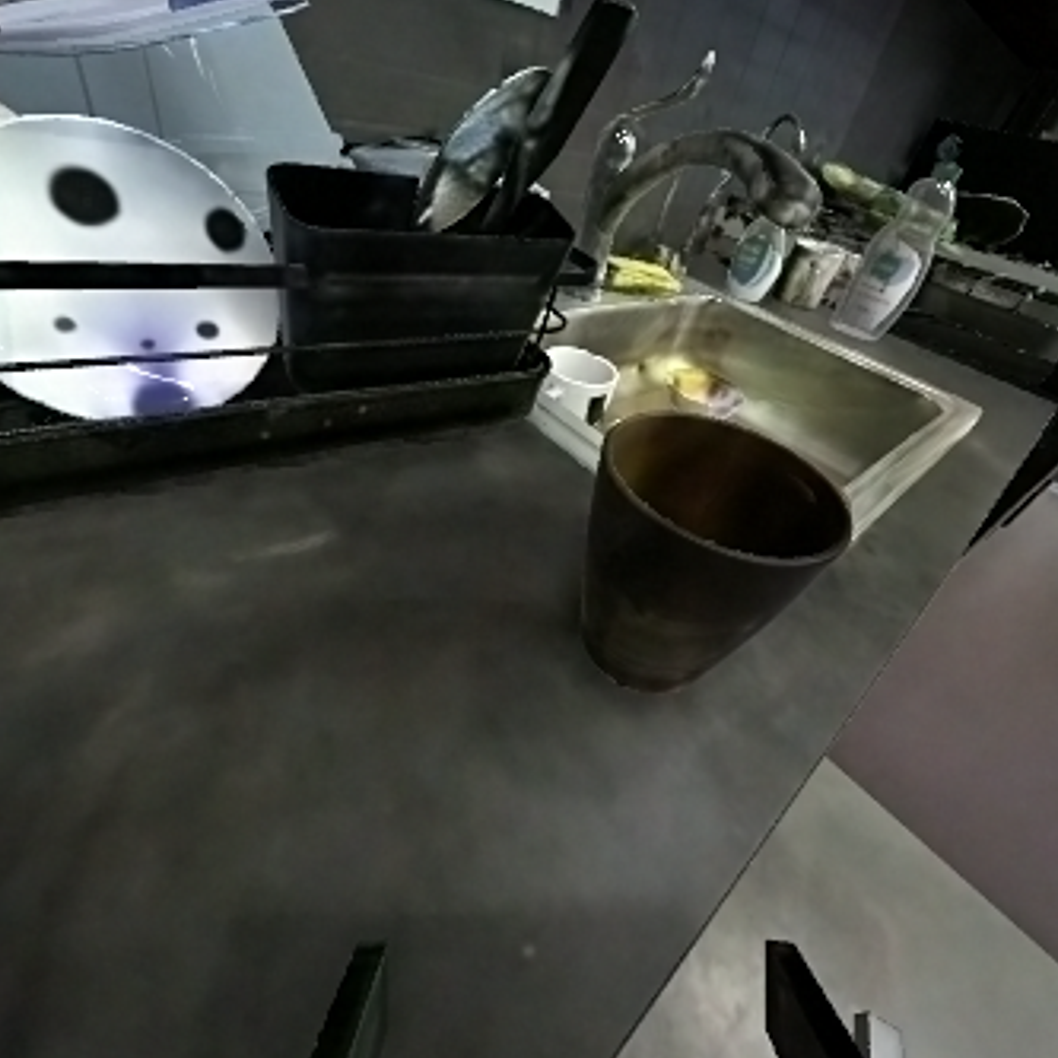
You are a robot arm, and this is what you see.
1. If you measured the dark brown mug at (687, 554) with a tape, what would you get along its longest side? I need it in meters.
0.116
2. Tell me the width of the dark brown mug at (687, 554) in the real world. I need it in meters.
0.083
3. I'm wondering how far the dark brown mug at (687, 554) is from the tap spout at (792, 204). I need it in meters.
0.365
